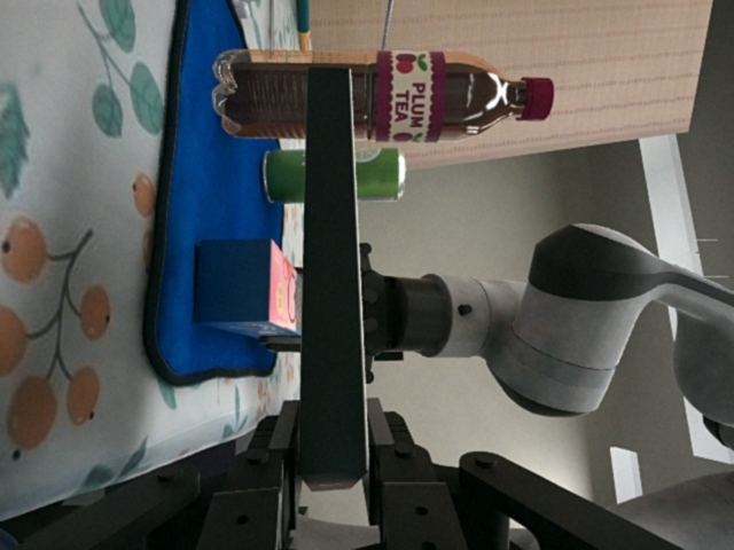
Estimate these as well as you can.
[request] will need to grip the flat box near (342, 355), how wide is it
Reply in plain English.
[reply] About 1.7 cm, judging by the image.
